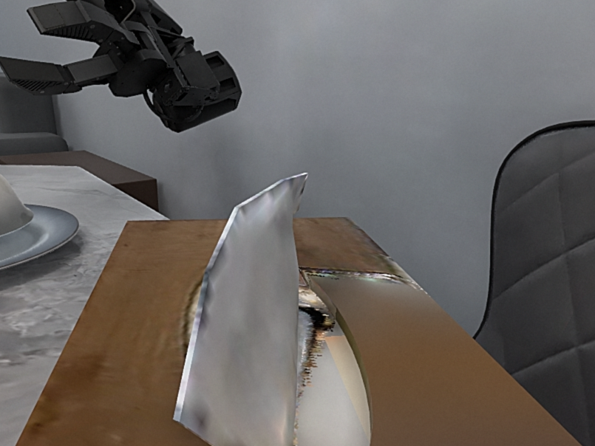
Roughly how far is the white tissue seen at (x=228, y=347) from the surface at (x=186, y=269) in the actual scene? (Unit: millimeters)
About 89 millimetres
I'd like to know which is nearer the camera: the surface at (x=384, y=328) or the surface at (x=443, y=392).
The surface at (x=443, y=392)
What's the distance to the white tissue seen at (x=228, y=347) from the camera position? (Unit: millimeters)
About 90 millimetres
